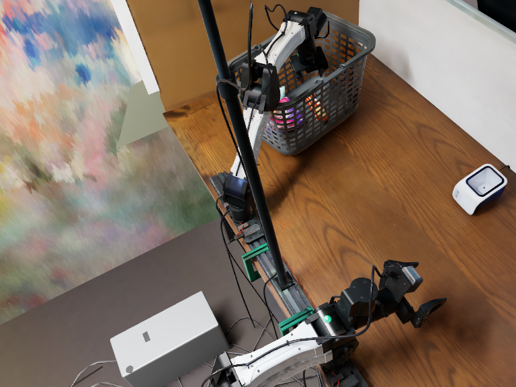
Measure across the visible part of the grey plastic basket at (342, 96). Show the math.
Physical span: about 45.8 cm
Opposite edges: (299, 152), (339, 16)
Apparent span = sqrt((339 - 299)^2 + (152 - 16)^2) = 142 px
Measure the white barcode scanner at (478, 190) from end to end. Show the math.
Physical span: about 13.7 cm
Opposite edges: (459, 204), (501, 174)
Apparent span = sqrt((501 - 459)^2 + (204 - 174)^2) = 52 px
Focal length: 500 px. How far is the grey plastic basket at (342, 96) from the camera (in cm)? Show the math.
Depth = focal length * physical span / apparent span = 500 * 45.8 / 142 = 161.3 cm
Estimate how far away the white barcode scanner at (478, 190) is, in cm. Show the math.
Depth = focal length * physical span / apparent span = 500 * 13.7 / 52 = 131.7 cm
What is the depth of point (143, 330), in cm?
187.3
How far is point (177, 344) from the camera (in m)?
1.82
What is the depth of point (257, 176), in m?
0.98
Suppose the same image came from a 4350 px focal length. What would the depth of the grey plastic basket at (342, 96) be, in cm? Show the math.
Depth = focal length * physical span / apparent span = 4350 * 45.8 / 142 = 1403.0 cm
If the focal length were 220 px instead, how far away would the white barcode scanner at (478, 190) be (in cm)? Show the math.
Depth = focal length * physical span / apparent span = 220 * 13.7 / 52 = 58.0 cm
